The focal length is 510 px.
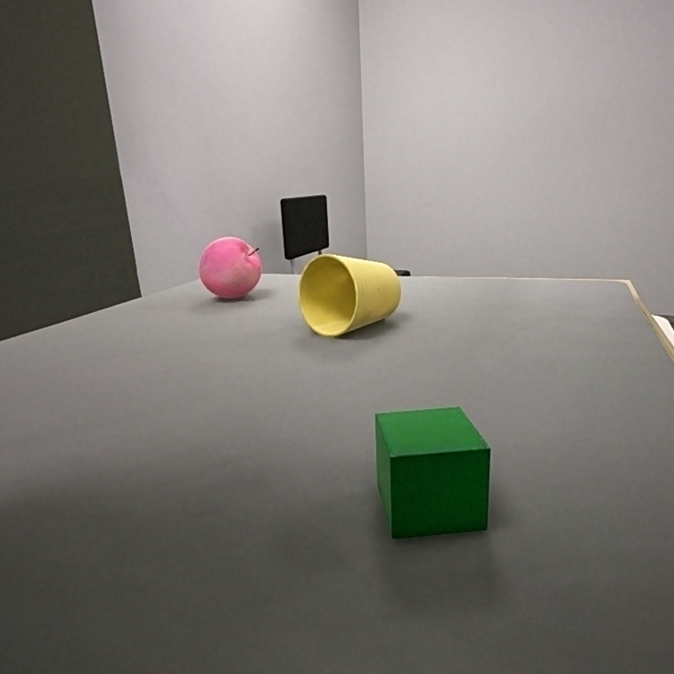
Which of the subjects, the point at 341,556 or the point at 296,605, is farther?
the point at 341,556

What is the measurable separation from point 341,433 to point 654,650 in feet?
0.57

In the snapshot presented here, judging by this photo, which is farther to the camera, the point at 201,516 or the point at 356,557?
the point at 201,516

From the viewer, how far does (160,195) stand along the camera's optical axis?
1782mm

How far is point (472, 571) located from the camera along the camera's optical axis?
18.4cm

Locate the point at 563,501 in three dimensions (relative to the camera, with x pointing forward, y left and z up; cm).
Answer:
(22.1, -9.9, -7.2)

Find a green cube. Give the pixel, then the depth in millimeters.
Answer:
(447, 457), 193 millimeters

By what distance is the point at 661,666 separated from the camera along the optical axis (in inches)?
5.73

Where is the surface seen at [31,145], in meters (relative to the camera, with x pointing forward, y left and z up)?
(1.239, 0.746, 0.467)

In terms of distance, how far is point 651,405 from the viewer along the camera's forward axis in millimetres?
306

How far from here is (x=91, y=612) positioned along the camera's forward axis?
176 mm

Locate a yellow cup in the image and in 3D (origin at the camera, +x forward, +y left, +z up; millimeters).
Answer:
(330, 308), at (517, 7, 29)

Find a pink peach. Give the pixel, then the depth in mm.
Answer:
(238, 269), 625 mm

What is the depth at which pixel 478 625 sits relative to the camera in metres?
0.16

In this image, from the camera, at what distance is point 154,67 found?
5.640 ft

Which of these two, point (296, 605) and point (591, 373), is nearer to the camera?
point (296, 605)

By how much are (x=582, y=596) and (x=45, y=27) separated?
5.220ft

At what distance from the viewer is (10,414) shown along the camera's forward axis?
13.51 inches

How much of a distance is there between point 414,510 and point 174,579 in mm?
94

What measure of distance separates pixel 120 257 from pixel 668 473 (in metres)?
1.54
